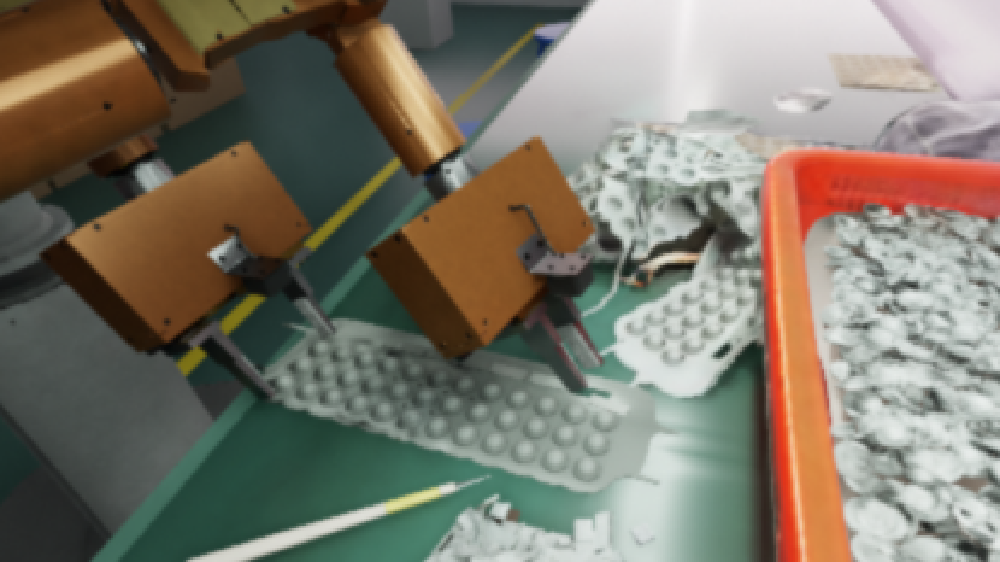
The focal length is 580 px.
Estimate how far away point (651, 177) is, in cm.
54.6
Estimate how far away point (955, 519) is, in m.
0.252
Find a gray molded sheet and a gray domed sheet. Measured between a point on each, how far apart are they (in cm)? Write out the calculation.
Gray molded sheet: at (367, 384), depth ≈ 46.4 cm
Gray domed sheet: at (663, 346), depth ≈ 49.7 cm
Gap in the image plane ≈ 24.5 cm
Depth gap = 49.7 - 46.4 = 3.3 cm
Distance = √(gap in the image plane² + depth gap²) = √(24.5² + 3.3²) = 24.7 cm
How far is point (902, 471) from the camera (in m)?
0.283
